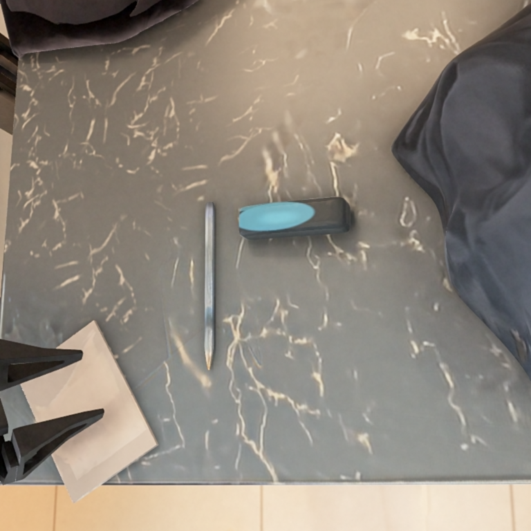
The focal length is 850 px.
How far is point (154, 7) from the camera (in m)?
0.786
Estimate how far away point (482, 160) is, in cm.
60.5
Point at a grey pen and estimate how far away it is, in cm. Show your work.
Pixel: (210, 324)
Edges: (209, 201), (209, 369)
Size in pixels = 369 - 201 = 168 px
Physical size ≈ 14.3 cm
Depth = focal length · physical size / size in pixels = 850 · 14.3 / 168 = 72.4 cm
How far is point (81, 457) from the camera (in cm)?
72.1
